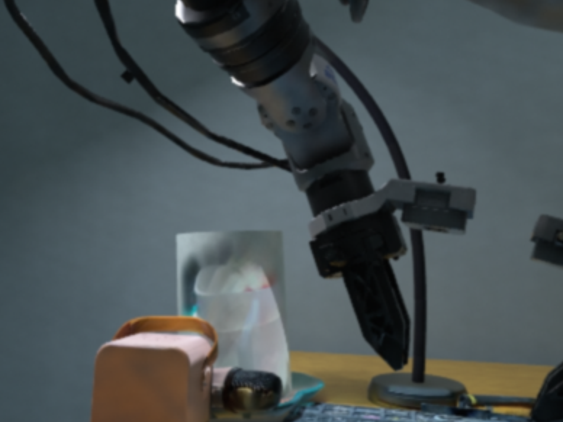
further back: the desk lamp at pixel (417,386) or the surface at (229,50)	the desk lamp at pixel (417,386)
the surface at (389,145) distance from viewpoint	24 in
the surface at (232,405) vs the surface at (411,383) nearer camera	the surface at (232,405)
